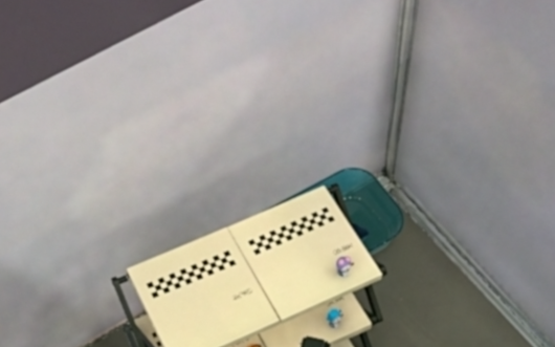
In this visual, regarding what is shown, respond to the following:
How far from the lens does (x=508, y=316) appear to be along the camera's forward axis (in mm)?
2587

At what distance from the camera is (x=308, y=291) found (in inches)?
82.76

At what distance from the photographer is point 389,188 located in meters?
2.81

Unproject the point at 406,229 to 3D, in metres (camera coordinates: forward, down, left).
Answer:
(2.708, 0.142, -0.326)

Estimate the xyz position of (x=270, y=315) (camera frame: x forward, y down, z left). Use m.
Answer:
(2.071, 0.278, 0.013)

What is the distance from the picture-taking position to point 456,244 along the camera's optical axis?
2713 millimetres

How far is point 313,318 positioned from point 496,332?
1.643 feet

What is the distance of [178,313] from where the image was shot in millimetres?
2069

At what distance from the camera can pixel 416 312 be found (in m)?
2.56

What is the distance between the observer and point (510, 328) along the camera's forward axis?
99.78 inches

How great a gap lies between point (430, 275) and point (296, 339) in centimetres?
50.3

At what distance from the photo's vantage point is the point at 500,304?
8.551 ft

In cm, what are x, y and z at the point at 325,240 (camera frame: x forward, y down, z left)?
(217.4, 13.8, -9.7)

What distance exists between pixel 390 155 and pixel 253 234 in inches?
28.20

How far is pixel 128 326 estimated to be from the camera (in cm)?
227.9
